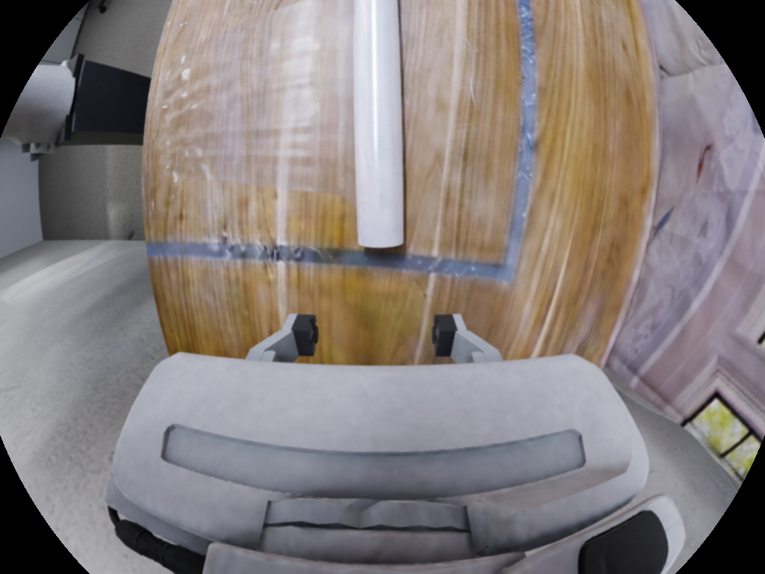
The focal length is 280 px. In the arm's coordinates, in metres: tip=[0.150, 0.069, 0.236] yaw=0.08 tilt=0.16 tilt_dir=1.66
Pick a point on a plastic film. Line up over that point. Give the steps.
Plastic film: at (235, 105)
Going straight down, the gripper lands at: (378, 253)
Gap right in the picture ≈ -0.159 m
Gap up in the picture ≈ 0.178 m
Picture right, in the arm's axes = (cos(yaw), sin(yaw)) = (cos(0.08), sin(0.08)) = (0.997, 0.080)
Picture up, in the arm's axes = (-sin(yaw), cos(yaw)) = (-0.080, 0.997)
Move = gap right * picture right + gap up * picture up = -0.159 * (0.997, 0.080) + 0.178 * (-0.080, 0.997) = (-0.173, 0.165) m
Goal = tip + move = (0.150, 0.069) + (-0.173, 0.165) = (-0.023, 0.234) m
Distance to move = sqrt((-0.173)^2 + 0.165^2) = 0.239 m
Lined up to begin with (within 0.02 m)? 0.239 >= 0.02, so no
